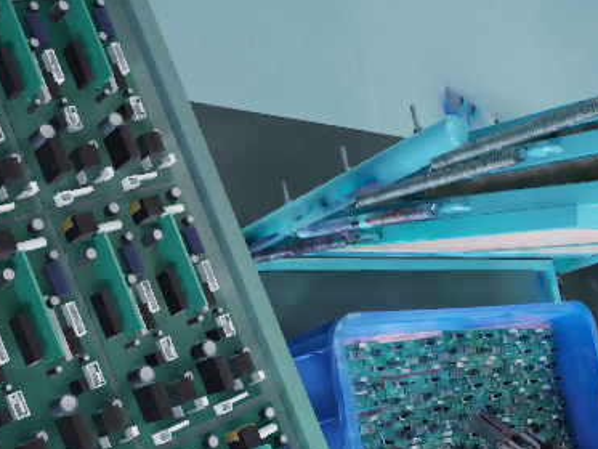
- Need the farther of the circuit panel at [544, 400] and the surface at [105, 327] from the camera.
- the circuit panel at [544, 400]
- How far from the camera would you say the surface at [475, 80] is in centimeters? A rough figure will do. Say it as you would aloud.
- two hundred eighty-six centimetres
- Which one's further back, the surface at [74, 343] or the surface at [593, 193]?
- the surface at [593, 193]
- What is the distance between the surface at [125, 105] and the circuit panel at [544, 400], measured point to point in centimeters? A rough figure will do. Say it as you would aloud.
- one hundred six centimetres
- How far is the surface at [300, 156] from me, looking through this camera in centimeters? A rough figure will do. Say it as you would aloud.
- two hundred twenty-nine centimetres
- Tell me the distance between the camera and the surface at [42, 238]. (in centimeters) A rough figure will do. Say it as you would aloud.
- sixty-four centimetres
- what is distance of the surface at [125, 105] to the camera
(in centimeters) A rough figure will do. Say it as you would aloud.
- seventy-one centimetres
